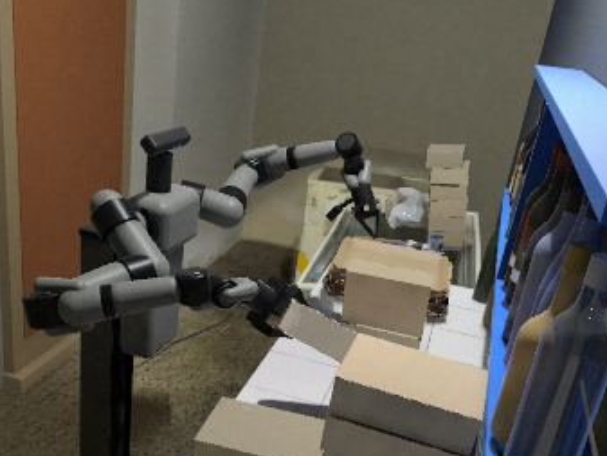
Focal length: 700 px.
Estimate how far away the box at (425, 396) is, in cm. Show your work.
True size ≈ 21.8 cm
Edges: (338, 370), (482, 414)
Size in the image = √((482 − 338)² + (414 − 370)²) = 151 px
Distance from the camera = focal length × true size ÷ size in the image = 700 × 21.8 ÷ 151 = 101.1 cm
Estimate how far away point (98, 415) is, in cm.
190.7
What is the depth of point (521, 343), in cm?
85.2
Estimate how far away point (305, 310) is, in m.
1.401
